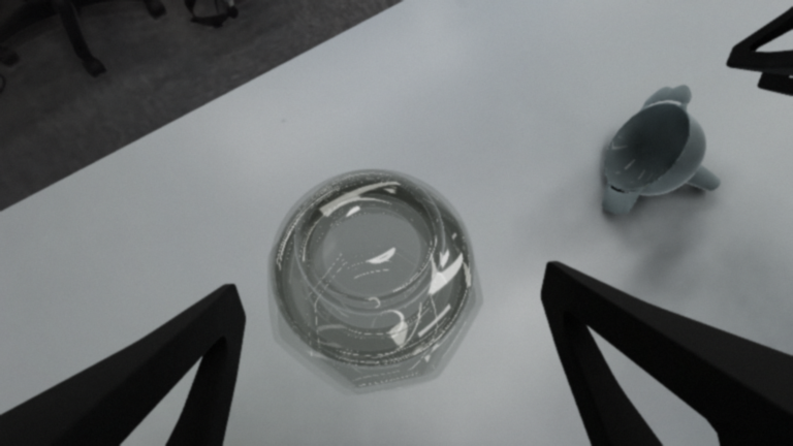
Could you tell me whether the clear jar lid would fit into a gap 8 in wide?
A. No B. Yes
B. Yes

Which object has the greater depth, the blue-grey plastic funnel or the clear jar lid?
A. the clear jar lid B. the blue-grey plastic funnel
B. the blue-grey plastic funnel

Based on this photo, what's the distance between the clear jar lid @ (399, 278) and the blue-grey plastic funnel @ (653, 165)?
A. 12.9 in B. 26.3 in C. 18.4 in
A. 12.9 in

